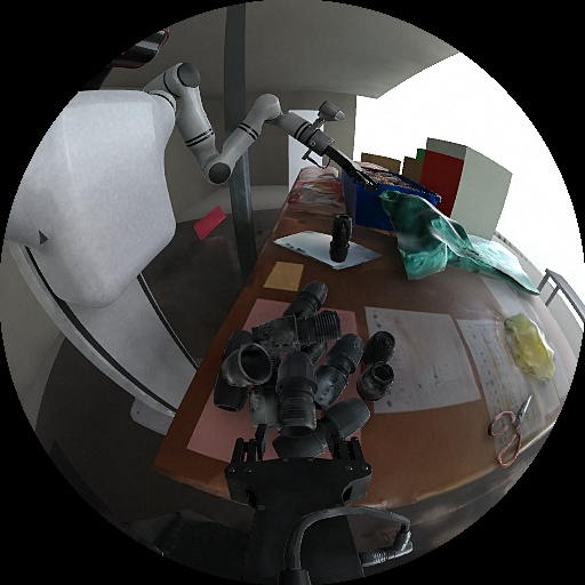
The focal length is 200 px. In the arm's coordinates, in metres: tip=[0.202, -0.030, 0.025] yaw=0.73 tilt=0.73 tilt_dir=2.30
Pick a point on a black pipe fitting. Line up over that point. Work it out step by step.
Black pipe fitting: at (289, 381)
Going straight down, the gripper lands at: (296, 438)
Error right in the picture ≈ -0.007 m
Error up in the picture ≈ 0.058 m
Picture right, in the arm's axes = (cos(yaw), sin(yaw)) = (cos(0.73), sin(0.73)) = (0.745, 0.667)
Picture up, in the arm's axes = (-sin(yaw), cos(yaw)) = (-0.667, 0.745)
Move = error right × picture right + error up × picture up = -0.007 × (0.745, 0.667) + 0.058 × (-0.667, 0.745) = (-0.044, 0.039) m
New position = tip + move = (0.202, -0.030) + (-0.044, 0.039) = (0.158, 0.009) m
Length of the move = √((-0.044)² + 0.039²) = 0.059 m
Lined up already (within 0.02 m)? 0.059 ≥ 0.02, so no
